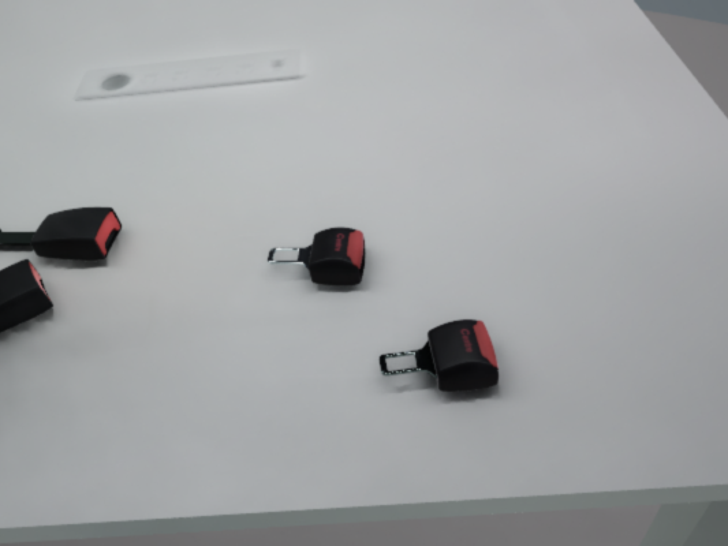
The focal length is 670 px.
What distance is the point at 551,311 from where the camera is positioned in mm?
564

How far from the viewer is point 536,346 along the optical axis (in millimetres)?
541

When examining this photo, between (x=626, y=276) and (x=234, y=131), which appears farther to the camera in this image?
(x=234, y=131)

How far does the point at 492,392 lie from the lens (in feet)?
1.687

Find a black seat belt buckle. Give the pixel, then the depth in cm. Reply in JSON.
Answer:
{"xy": [103, 230], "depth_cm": 64.5}

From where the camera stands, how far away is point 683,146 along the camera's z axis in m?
0.702

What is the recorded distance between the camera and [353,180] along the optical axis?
707mm

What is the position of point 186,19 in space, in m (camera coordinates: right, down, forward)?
(-0.270, -0.385, 1.011)

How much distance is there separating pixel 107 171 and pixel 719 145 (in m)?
0.659

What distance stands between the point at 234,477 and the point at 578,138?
50.0cm

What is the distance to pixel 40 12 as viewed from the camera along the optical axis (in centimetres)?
107.6

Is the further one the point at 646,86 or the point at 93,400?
the point at 646,86

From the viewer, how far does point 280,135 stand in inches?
30.55

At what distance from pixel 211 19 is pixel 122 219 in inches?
17.72

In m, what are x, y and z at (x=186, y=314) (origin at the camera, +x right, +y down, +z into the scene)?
(-0.158, 0.037, 0.594)

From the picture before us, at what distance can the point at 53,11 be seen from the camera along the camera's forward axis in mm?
1075

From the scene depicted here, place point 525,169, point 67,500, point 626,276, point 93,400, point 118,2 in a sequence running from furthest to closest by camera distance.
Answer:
point 118,2
point 525,169
point 626,276
point 93,400
point 67,500

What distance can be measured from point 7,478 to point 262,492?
0.643ft
